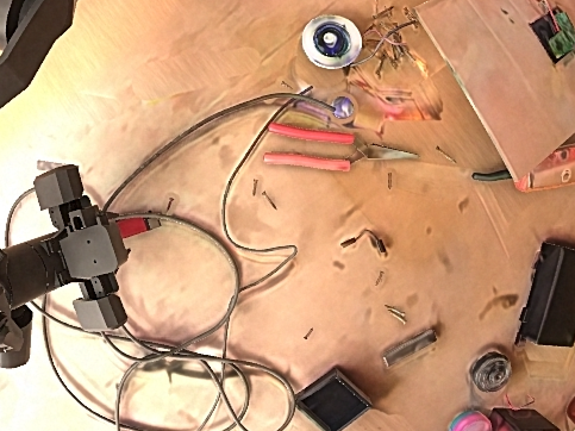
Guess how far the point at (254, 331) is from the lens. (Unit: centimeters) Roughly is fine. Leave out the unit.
56
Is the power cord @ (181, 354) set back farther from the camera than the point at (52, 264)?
yes
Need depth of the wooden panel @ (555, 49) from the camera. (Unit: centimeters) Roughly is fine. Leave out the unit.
48
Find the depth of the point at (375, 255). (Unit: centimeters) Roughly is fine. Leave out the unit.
56
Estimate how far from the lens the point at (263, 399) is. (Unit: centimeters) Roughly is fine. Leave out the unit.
57
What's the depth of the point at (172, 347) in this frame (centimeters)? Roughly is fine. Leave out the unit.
55
